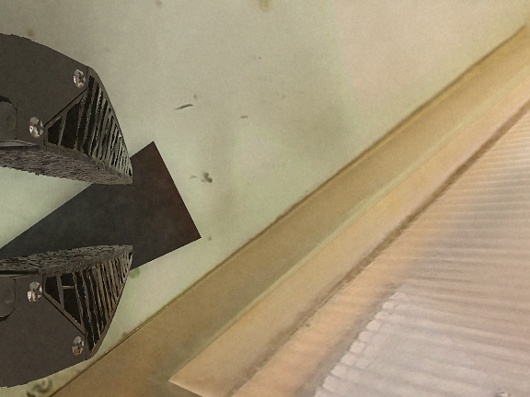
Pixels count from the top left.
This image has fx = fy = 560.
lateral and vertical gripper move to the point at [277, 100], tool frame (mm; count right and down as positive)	(+42, -59)
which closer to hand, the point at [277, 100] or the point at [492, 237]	point at [277, 100]
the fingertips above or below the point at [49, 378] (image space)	above
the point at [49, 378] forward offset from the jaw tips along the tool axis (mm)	10
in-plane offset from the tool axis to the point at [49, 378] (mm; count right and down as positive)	(-31, +61)
